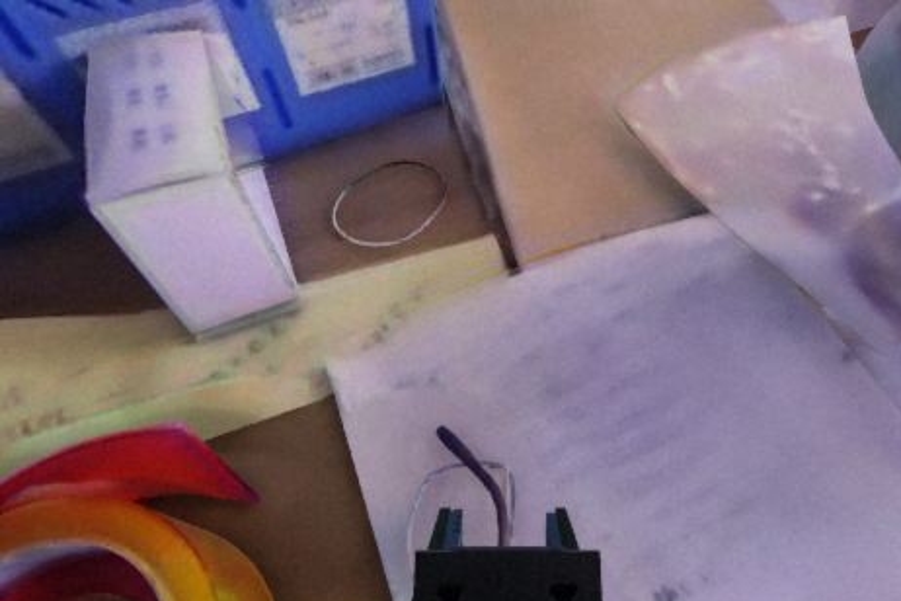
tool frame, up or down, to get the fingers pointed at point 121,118 To aim directly at point 121,118, the end effector must shift, in its own frame, up.
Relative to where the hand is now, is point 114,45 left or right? It's left for point 114,45.
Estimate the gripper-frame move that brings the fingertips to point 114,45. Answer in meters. The gripper should go 0.173 meters to the left, 0.182 meters up and 0.095 meters forward.
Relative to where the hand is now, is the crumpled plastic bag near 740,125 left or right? It's right for the crumpled plastic bag near 740,125.
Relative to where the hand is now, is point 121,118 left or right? It's left for point 121,118.
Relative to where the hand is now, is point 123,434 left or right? It's left for point 123,434.
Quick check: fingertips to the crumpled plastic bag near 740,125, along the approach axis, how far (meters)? About 0.136 meters, forward only.
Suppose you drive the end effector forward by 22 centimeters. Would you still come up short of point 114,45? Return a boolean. False
